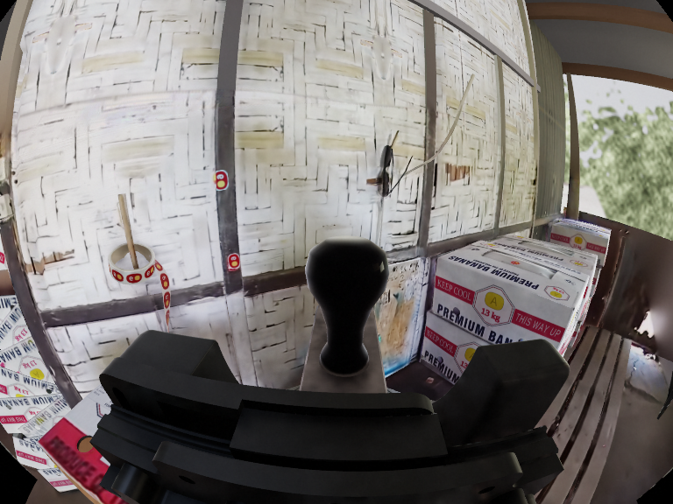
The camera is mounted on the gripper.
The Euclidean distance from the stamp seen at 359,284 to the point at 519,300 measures 81.7 cm.
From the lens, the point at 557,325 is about 60.2 cm away.
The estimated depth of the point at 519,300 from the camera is 70.5 cm.
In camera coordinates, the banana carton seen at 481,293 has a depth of 81.9 cm.
